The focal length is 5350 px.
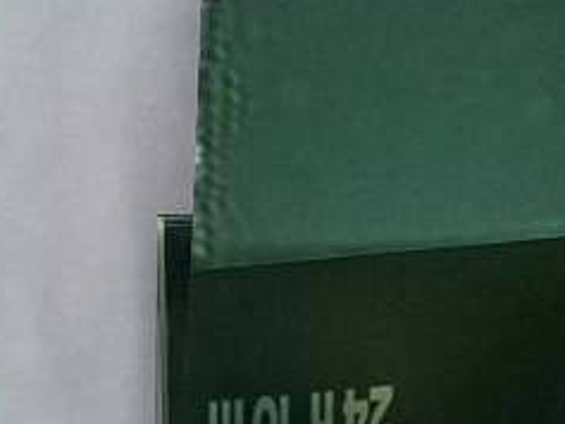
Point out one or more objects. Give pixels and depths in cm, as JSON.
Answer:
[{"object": "black box", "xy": [346, 329], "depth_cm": 119.9}]

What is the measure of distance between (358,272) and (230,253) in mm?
29

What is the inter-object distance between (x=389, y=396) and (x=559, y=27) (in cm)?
9.7

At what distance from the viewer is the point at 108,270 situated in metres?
1.313

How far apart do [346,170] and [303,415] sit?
2.21 inches

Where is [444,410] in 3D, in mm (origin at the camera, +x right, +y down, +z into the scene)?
(37, 45, 1206)

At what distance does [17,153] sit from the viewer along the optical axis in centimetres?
131.4

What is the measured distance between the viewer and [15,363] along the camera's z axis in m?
1.310

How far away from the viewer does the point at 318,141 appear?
121.1cm

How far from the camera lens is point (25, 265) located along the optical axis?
1.312 metres

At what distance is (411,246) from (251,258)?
3.6 cm

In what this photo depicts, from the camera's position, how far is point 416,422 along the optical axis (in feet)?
3.957

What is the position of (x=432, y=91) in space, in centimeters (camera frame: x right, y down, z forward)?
(3.4, -2.7, 121.7)

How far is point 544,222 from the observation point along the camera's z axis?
1.197 metres

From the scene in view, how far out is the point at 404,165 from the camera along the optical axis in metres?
1.206
